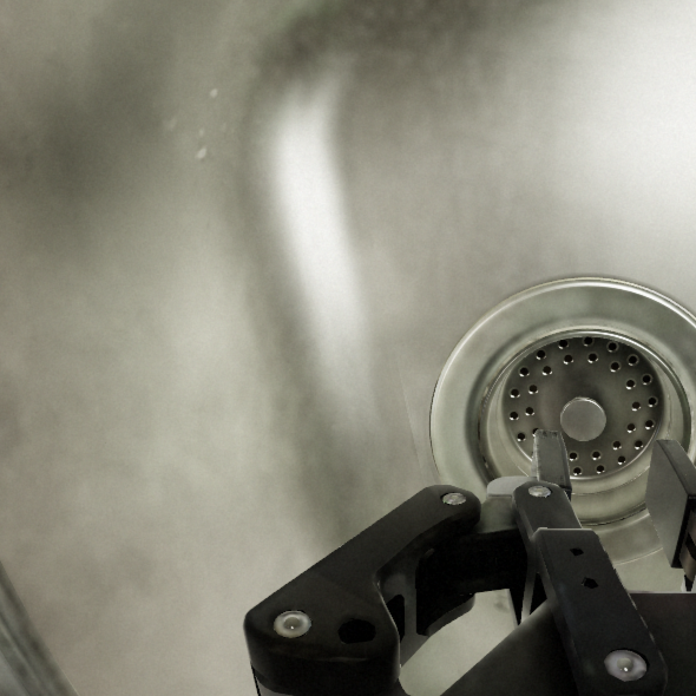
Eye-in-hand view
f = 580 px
Which sits further from the lens, point (x=636, y=373) or point (x=194, y=461)? Reply in plain English.
Of the pair point (x=194, y=461) and point (x=636, y=373), the one farther out is point (x=636, y=373).
How far is point (x=230, y=415) located from point (x=194, y=461)? Reply in plain English.
The direct distance between point (x=230, y=415) and point (x=194, y=461) works out to 1.0in.
Work out how far point (x=236, y=427) is from the camera's viewpoint. Reply in plain English.
Point (x=236, y=427) lies at roughly 7.5in from the camera.
depth check: point (x=419, y=274) vs point (x=632, y=258), which is farther
Reply in plain English.
Comparing point (x=419, y=274) with point (x=632, y=258), the object at greater depth is point (x=419, y=274).
Is the camera more than 3in away from point (x=230, y=415)? True or false?
true
What's the spatial distance between point (x=419, y=274) and point (x=632, y=258)? Reply in plain English.
The distance from point (x=419, y=274) to point (x=632, y=258) is 2.9in.
If I drew a straight line from point (x=636, y=373) to point (x=236, y=427), how long would it be? Reply in plain English.
The distance of point (x=636, y=373) from point (x=236, y=427) is about 6.0in.
Compute the depth of point (x=271, y=681) in camera coordinates. Reply in plain English.
Point (x=271, y=681) has a depth from the camera of 3.0in.
